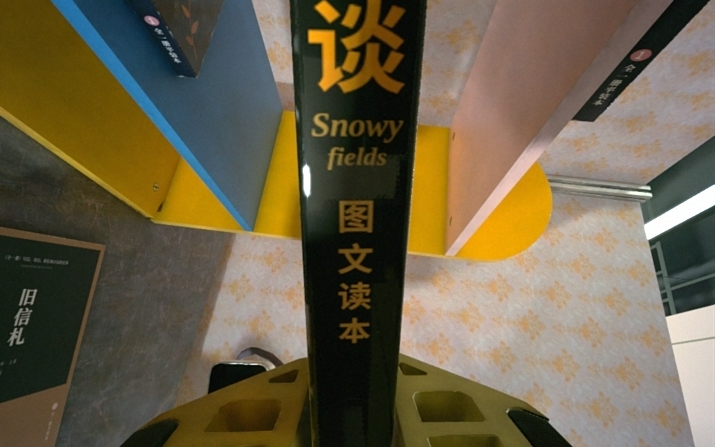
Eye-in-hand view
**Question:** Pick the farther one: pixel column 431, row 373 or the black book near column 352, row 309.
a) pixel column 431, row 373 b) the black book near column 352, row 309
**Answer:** a)

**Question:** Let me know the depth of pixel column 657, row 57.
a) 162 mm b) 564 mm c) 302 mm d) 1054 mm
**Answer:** b)

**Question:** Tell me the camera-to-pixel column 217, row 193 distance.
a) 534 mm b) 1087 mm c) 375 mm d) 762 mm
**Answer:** c)

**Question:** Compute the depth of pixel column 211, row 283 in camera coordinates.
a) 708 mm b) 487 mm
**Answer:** a)

